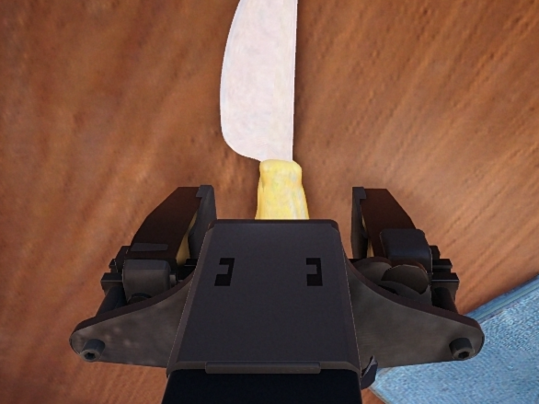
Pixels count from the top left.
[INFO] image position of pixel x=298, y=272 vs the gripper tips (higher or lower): lower
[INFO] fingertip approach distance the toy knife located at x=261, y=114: 8 millimeters
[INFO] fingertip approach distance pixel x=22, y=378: 13 millimeters
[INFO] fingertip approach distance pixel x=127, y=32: 14 millimeters
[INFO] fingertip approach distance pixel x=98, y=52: 14 millimeters
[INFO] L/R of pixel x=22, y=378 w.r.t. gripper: left
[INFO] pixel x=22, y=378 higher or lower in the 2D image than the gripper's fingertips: lower
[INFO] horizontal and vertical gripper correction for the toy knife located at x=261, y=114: left: 7 millimeters, up: 33 millimeters
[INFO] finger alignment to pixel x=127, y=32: left: 52 millimeters, up: 60 millimeters
